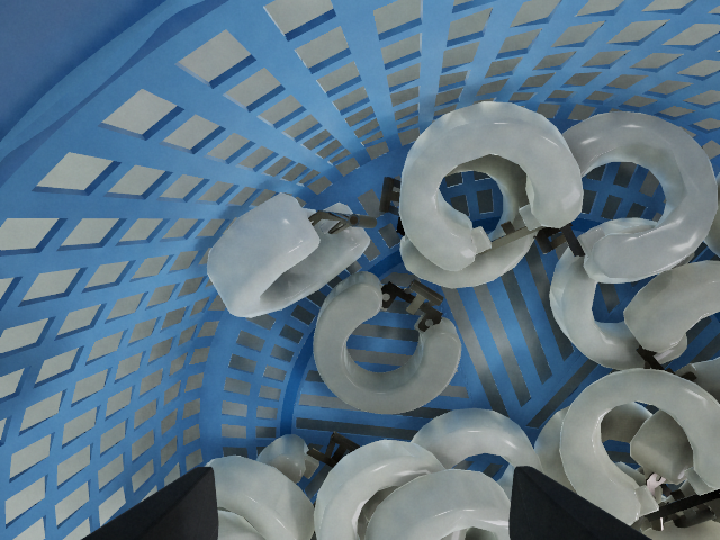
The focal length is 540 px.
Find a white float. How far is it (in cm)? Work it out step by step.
Pixel: (393, 397)
Opposite edges: (313, 333), (459, 357)
Apparent span = √((459 - 313)² + (357 - 333)²) = 148 px
True span ≈ 4.1 cm
Depth = focal length × true span / apparent span = 540 × 4.1 / 148 = 15.0 cm
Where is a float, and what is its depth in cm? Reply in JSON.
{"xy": [459, 242], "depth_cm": 12.9}
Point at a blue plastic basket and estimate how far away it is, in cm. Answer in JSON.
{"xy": [72, 61], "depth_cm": 5.0}
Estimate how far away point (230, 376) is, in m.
0.17
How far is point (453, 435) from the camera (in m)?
0.15
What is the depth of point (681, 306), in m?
0.13
